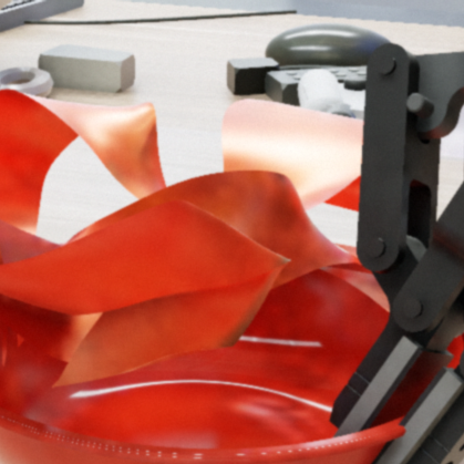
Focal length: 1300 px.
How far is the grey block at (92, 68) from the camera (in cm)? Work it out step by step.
Actual size ≈ 7.8 cm
Edges: (37, 63), (134, 73)
Size in pixels = √((134 - 37)² + (73 - 63)²) = 98 px
Depth = focal length × actual size / size in pixels = 1300 × 7.8 / 98 = 103.5 cm
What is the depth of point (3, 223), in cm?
36.1
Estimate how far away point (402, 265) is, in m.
0.336
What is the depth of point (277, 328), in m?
0.449
